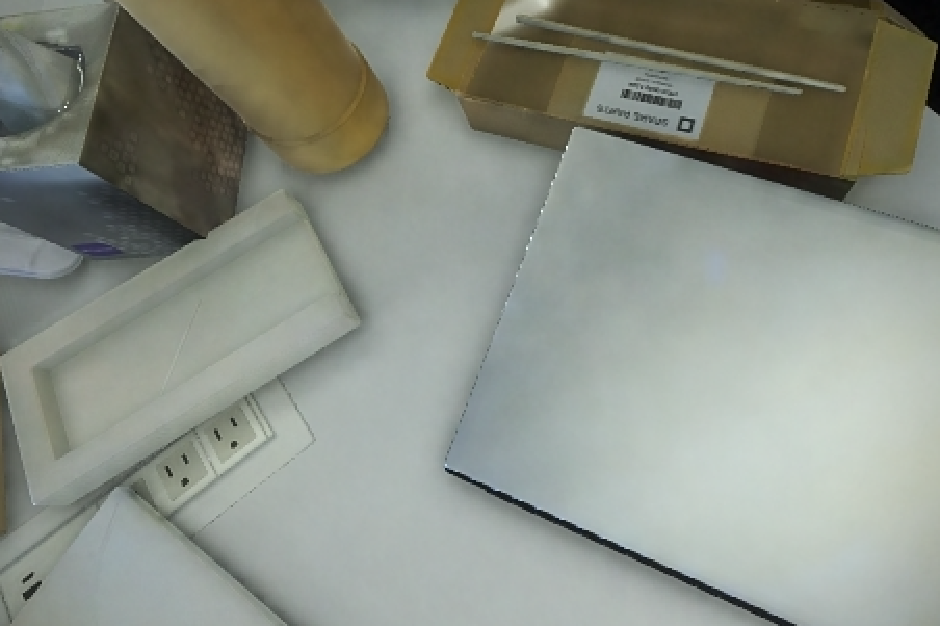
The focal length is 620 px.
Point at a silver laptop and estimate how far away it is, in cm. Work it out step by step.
Location: (866, 458)
Endpoints: (765, 618), (881, 212)
Size in pixels = √((881 − 765)² + (618 − 212)²) = 422 px
True size ≈ 22.6 cm
Depth = focal length × true size / size in pixels = 620 × 22.6 / 422 = 33.2 cm
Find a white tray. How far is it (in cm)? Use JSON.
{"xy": [132, 402], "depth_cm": 41.7}
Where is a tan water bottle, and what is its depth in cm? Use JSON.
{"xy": [273, 15], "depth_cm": 34.0}
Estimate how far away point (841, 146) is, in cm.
37.4
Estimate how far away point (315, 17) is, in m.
0.37
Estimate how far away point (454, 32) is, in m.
0.44
